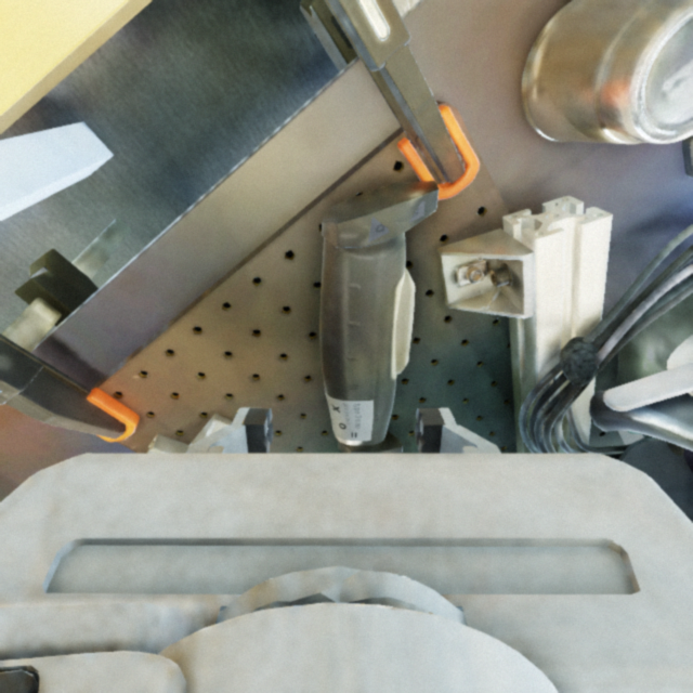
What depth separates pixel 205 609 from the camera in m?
0.086

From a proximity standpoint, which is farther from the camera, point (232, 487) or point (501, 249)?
point (501, 249)

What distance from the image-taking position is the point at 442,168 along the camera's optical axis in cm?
19.7

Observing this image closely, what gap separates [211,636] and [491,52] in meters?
0.252

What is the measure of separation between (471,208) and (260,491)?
19.0 cm

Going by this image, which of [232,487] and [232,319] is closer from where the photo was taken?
[232,487]

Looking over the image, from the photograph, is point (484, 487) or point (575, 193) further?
point (575, 193)

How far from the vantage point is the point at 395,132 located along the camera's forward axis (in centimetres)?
21.0

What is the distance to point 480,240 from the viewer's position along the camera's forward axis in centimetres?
23.1

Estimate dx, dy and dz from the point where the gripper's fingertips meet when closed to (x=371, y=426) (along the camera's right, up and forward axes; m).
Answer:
(0.018, -0.018, 0.074)

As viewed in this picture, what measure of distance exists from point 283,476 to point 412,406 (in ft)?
0.647

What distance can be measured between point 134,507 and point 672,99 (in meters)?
0.239

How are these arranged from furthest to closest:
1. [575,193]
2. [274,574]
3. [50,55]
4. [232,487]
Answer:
[575,193]
[50,55]
[232,487]
[274,574]

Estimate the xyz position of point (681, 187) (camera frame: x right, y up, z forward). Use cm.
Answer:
(21.0, 9.9, 25.1)

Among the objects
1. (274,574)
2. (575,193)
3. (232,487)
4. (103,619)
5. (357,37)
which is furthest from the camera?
(575,193)

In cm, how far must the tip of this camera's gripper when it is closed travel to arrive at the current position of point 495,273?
12.1

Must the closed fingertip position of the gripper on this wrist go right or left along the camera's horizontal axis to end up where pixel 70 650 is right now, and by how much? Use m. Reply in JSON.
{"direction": "left", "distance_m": 0.048}

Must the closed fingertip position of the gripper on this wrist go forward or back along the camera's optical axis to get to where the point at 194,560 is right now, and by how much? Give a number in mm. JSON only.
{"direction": "back", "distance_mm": 91}

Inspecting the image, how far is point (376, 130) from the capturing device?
212mm

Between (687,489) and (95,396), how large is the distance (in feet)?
1.371

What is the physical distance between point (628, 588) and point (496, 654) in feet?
0.183

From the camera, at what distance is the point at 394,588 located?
0.079 m

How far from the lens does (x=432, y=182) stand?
0.664 feet

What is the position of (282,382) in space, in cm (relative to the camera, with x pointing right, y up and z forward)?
(-4.5, -2.6, 28.2)

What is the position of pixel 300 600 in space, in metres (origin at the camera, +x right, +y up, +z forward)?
(-0.009, -0.049, 0.077)

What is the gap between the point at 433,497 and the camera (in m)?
0.119

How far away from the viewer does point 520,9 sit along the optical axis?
190 millimetres
